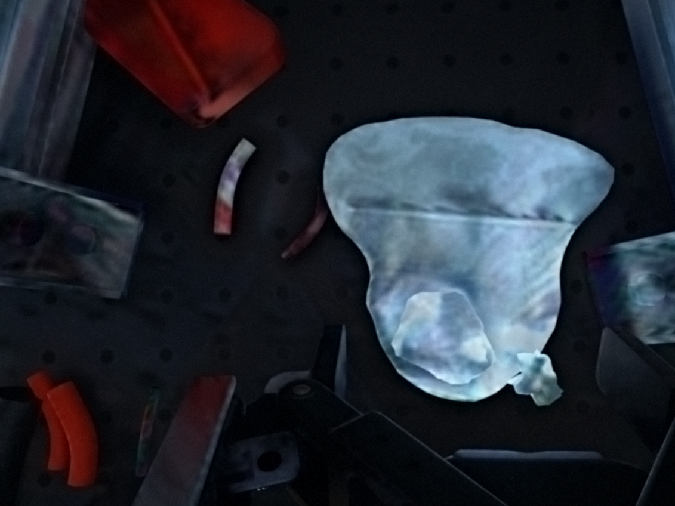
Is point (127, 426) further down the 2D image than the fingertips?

yes

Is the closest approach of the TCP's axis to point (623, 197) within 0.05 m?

no

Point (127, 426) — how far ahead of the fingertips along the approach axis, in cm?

1.2 cm

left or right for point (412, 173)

left

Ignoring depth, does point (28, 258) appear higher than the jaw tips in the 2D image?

yes

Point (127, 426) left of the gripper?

yes

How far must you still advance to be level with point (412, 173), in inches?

1.2 in

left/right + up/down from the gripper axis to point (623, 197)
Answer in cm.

right by 7.4 cm / up by 4.2 cm

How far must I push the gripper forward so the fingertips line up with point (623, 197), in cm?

4.9 cm

